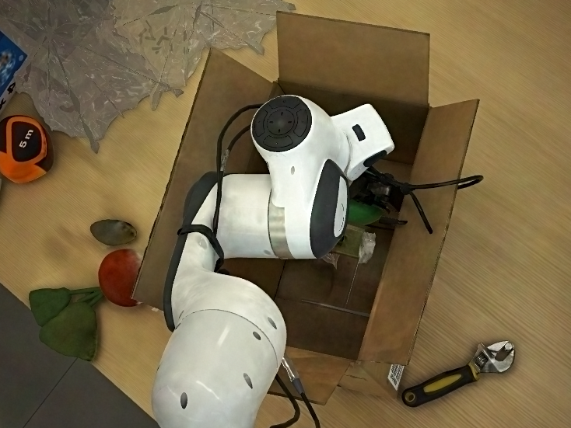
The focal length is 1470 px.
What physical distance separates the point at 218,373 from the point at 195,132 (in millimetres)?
491

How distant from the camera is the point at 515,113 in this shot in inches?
80.57

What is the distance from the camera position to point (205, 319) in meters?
1.410

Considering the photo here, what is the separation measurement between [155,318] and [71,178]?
259mm

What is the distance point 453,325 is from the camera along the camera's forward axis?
1983 mm

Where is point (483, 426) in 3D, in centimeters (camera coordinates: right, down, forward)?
(26.1, 28.1, 193.5)

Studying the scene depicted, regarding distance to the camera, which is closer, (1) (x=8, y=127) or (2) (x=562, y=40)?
(2) (x=562, y=40)

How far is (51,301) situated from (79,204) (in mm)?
152

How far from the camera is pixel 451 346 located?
1976 millimetres

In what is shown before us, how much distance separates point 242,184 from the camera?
1.645 metres

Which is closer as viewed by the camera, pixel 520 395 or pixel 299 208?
pixel 299 208

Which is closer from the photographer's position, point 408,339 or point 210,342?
point 210,342

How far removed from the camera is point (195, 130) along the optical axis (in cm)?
178.2

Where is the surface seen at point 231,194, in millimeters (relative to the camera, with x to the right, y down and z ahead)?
(-60, -22, 1639)

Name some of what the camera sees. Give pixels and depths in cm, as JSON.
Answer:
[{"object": "plush toy", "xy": [77, 320], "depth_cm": 210.5}, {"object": "tape measure", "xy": [30, 139], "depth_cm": 217.5}]

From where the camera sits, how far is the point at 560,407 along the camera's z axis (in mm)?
1918

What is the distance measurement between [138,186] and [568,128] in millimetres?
626

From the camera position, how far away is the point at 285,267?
6.759 feet
